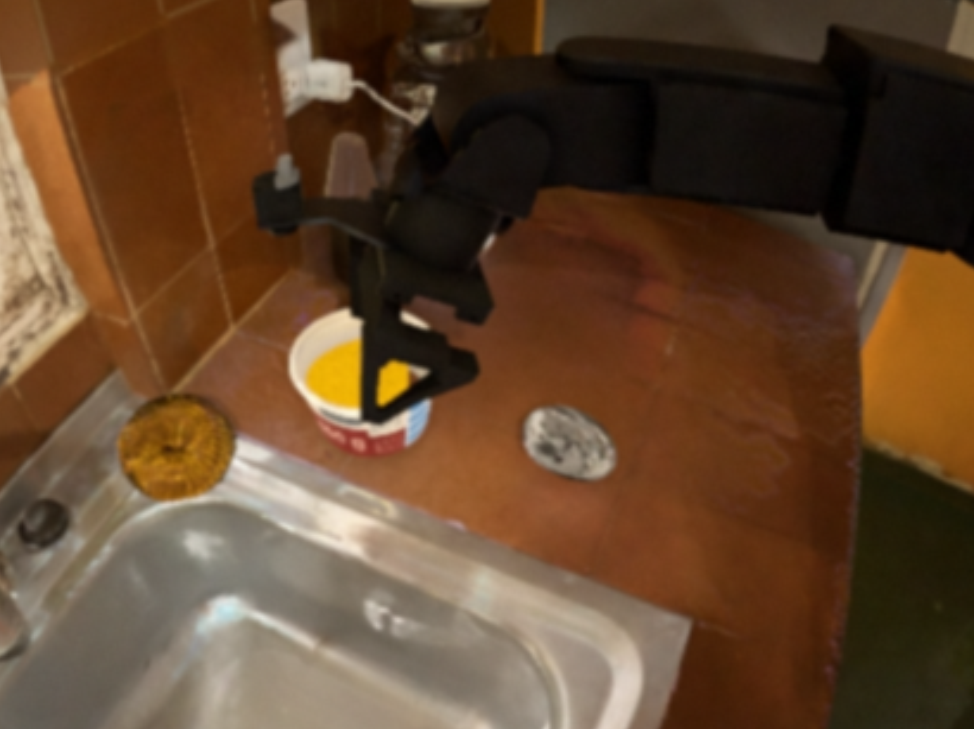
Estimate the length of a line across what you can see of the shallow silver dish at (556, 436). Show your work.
Real size: about 7.6 cm
Endpoints: (525, 421), (615, 466)
Size in pixels = sqrt((615 - 525)^2 + (466 - 421)^2) = 101 px
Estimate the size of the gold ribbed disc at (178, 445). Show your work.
Real size: about 8.5 cm
Endpoints: (178, 394), (178, 500)
Size in pixels = 500 - 394 = 106 px
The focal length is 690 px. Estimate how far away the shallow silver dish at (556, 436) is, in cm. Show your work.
Depth = focal length * real size / size in pixels = 690 * 7.6 / 101 = 51.9 cm
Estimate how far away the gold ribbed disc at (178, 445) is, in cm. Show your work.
Depth = focal length * real size / size in pixels = 690 * 8.5 / 106 = 55.3 cm
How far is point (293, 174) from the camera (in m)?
0.336
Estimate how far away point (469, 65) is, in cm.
32.2
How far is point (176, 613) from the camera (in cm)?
60.2
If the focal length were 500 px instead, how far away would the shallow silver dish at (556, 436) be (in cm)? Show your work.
Depth = focal length * real size / size in pixels = 500 * 7.6 / 101 = 37.6 cm
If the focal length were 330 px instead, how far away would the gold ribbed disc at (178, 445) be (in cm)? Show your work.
Depth = focal length * real size / size in pixels = 330 * 8.5 / 106 = 26.5 cm
